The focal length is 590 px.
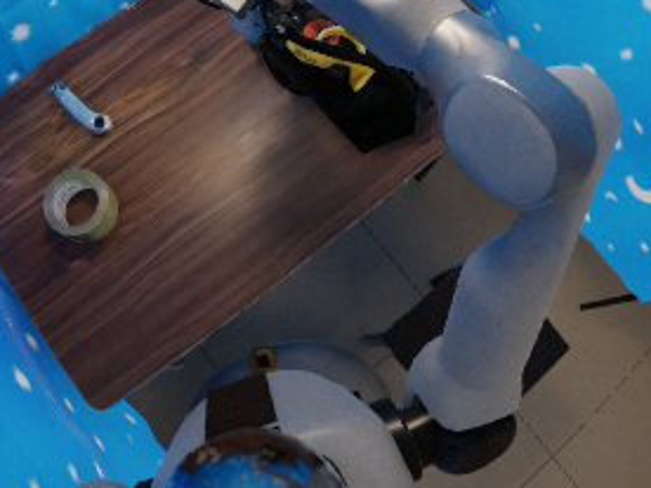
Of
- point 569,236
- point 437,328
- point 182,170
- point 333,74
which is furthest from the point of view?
point 437,328

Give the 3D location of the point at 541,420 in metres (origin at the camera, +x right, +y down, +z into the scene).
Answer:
(0.666, 0.555, 1.682)

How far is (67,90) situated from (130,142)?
0.164m

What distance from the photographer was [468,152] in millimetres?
402

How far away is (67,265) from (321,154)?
1.581 ft

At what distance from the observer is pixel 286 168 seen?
99.6 cm

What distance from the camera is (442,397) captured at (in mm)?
559

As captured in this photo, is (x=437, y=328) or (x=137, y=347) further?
(x=437, y=328)

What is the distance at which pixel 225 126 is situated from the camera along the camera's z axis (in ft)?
3.285

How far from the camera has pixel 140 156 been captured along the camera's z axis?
0.979 metres

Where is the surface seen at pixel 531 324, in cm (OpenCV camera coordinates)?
(17.8, 7.2, 48.3)

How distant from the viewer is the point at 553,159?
1.164ft

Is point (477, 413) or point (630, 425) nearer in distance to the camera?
point (477, 413)

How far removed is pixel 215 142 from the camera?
0.995m

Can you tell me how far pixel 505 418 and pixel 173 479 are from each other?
1.224 ft

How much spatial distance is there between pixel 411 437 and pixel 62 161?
2.495 ft

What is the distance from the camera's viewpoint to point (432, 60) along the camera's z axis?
0.422m
